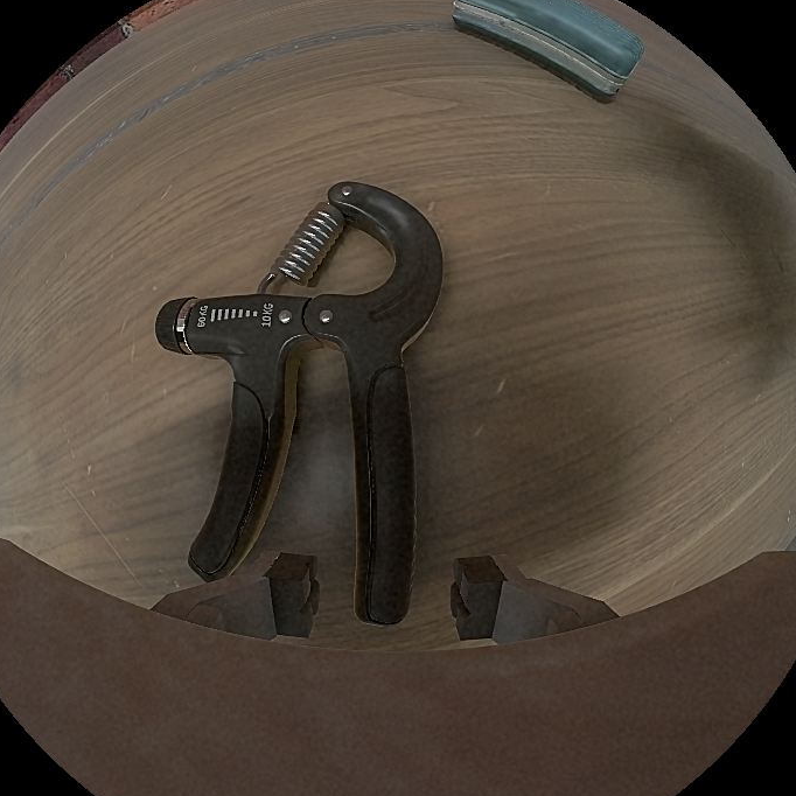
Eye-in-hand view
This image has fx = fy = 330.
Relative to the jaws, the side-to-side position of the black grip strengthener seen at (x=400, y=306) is 0.005 m right.
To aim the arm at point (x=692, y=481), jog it 0.161 m right and 0.010 m up.
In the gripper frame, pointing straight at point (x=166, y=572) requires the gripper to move down.
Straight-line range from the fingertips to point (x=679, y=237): 0.221 m.
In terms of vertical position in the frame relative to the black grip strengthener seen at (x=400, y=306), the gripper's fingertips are further down.
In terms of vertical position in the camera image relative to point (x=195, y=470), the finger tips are further down.
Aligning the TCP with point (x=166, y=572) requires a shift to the left.
